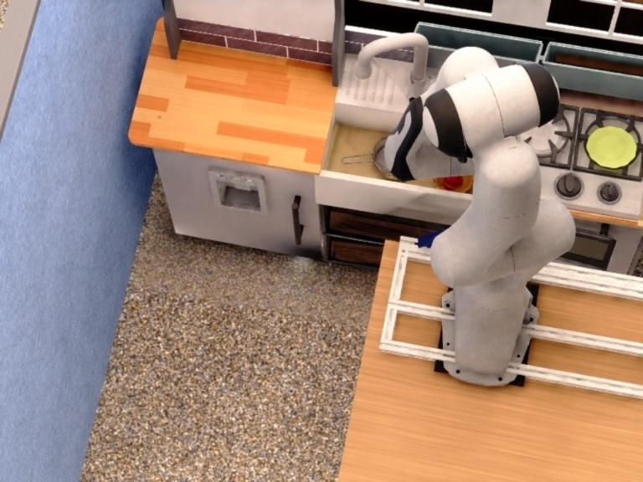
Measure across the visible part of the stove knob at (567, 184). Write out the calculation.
True size ≈ 4.7 cm
Opposite edges: (560, 177), (577, 194)
Size in the image = √((577 − 560)² + (194 − 177)²) = 24 px
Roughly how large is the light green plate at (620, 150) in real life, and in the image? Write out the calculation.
True size ≈ 9.4 cm
Opposite edges: (587, 142), (635, 151)
Size in the image = √((635 − 587)² + (151 − 142)²) = 49 px
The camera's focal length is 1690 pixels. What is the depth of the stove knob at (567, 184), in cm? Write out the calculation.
Distance from the camera = focal length × true size / size in the image = 1690 × 4.7 / 24 = 331.0 cm
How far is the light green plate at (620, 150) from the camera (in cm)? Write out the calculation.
Distance from the camera = focal length × true size / size in the image = 1690 × 9.4 / 49 = 324.2 cm
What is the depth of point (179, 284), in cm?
383.7
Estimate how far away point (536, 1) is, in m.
3.124
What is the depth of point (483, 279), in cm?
288.6
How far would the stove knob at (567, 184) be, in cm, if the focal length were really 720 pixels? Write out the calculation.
Distance from the camera = focal length × true size / size in the image = 720 × 4.7 / 24 = 141.0 cm
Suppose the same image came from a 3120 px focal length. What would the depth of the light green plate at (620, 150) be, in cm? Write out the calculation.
Distance from the camera = focal length × true size / size in the image = 3120 × 9.4 / 49 = 598.5 cm
